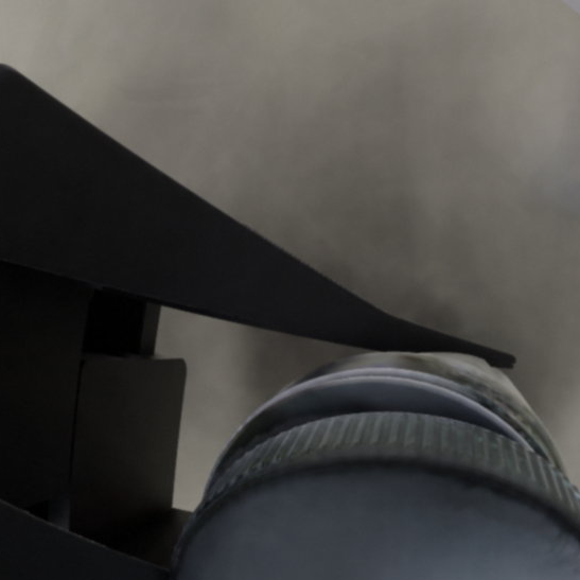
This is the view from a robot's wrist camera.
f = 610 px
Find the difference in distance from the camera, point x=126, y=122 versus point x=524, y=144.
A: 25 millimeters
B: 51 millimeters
B
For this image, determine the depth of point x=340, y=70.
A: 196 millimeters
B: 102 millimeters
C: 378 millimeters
A
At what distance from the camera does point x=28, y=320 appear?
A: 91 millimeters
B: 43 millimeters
A
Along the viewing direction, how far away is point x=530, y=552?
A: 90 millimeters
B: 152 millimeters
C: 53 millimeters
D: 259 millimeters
C
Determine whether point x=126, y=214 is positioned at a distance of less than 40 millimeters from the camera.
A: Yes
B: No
B
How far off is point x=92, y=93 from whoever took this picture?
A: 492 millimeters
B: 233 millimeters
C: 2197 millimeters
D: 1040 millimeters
B
